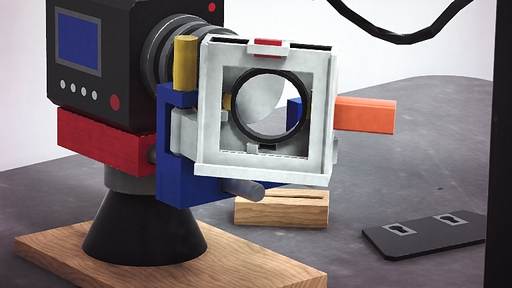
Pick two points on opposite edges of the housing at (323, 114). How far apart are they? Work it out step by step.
Physical size ≈ 11.7 cm
Edges: (198, 104), (394, 120)
Size in pixels = √((394 − 198)² + (120 − 104)²) = 197 px
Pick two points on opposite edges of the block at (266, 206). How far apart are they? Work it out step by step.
Physical size ≈ 7.3 cm
Edges: (234, 205), (328, 209)
Size in pixels = √((328 − 234)² + (209 − 205)²) = 94 px
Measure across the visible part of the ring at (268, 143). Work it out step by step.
Physical size ≈ 4.9 cm
Edges: (241, 132), (297, 76)
Size in pixels = √((297 − 241)² + (132 − 76)²) = 79 px
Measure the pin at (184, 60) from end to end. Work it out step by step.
Physical size ≈ 3.4 cm
Edges: (184, 91), (185, 35)
Size in pixels = √((185 − 184)² + (91 − 35)²) = 56 px
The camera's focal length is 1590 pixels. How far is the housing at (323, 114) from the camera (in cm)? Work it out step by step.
Depth = focal length × physical size ÷ size in pixels = 1590 × 11.7 ÷ 197 = 94.4 cm
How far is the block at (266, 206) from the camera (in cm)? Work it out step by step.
Depth = focal length × physical size ÷ size in pixels = 1590 × 7.3 ÷ 94 = 123.5 cm
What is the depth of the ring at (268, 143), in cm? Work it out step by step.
Depth = focal length × physical size ÷ size in pixels = 1590 × 4.9 ÷ 79 = 98.6 cm
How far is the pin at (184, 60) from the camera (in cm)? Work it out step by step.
Depth = focal length × physical size ÷ size in pixels = 1590 × 3.4 ÷ 56 = 96.5 cm
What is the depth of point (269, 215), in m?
1.22
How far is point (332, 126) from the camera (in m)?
0.94
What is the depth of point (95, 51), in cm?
107.4
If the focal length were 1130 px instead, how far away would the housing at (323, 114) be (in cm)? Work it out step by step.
Depth = focal length × physical size ÷ size in pixels = 1130 × 11.7 ÷ 197 = 67.1 cm
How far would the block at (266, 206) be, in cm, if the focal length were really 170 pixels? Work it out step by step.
Depth = focal length × physical size ÷ size in pixels = 170 × 7.3 ÷ 94 = 13.2 cm
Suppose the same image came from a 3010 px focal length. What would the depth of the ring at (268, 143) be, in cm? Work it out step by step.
Depth = focal length × physical size ÷ size in pixels = 3010 × 4.9 ÷ 79 = 186.7 cm
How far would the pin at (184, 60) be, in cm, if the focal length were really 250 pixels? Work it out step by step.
Depth = focal length × physical size ÷ size in pixels = 250 × 3.4 ÷ 56 = 15.2 cm
